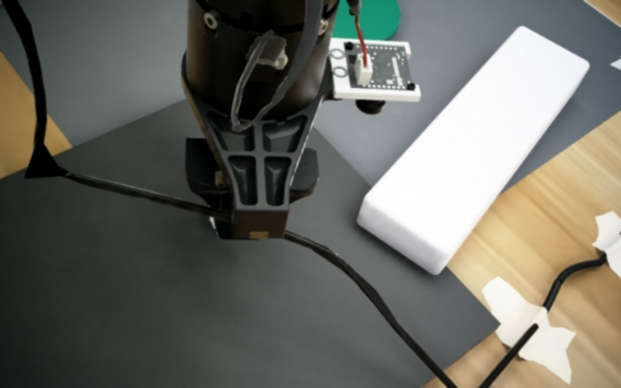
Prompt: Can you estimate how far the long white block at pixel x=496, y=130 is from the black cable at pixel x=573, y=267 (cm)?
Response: 9.1

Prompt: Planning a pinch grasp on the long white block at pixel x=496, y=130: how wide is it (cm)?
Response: 5.6

